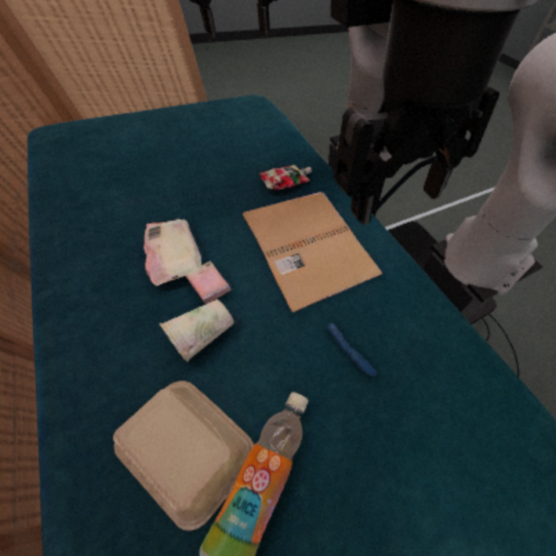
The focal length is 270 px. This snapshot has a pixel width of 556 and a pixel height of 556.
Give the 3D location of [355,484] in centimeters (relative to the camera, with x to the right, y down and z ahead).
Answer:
(11.9, 29.7, 36.0)

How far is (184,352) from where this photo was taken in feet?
1.517

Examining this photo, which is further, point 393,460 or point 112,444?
point 112,444

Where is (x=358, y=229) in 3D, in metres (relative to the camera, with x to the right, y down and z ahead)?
(0.212, -0.115, 0.642)

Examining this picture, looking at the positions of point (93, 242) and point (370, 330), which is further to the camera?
point (93, 242)

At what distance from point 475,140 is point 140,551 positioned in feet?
1.960

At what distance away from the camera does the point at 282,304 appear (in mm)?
547

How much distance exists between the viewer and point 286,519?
0.356 metres

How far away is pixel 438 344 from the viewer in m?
0.454

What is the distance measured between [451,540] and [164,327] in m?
0.504

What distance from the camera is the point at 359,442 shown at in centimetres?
38.9

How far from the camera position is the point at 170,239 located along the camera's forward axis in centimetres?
63.4

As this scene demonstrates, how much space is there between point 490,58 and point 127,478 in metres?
0.585

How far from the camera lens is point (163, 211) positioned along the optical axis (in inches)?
28.81

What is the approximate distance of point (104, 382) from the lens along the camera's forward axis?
1.655 ft

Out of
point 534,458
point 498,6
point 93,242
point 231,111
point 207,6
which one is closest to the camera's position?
point 498,6

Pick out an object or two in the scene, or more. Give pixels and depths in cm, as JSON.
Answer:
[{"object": "brown spiral notebook", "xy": [294, 226], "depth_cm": 65.9}, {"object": "white paper cup", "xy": [188, 342], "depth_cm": 46.4}, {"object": "plastic bottle", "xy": [222, 551], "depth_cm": 30.6}, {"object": "small pink block", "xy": [209, 273], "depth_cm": 58.1}, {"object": "beige food container", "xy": [171, 464], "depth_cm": 37.6}]

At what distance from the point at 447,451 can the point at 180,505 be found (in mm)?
371
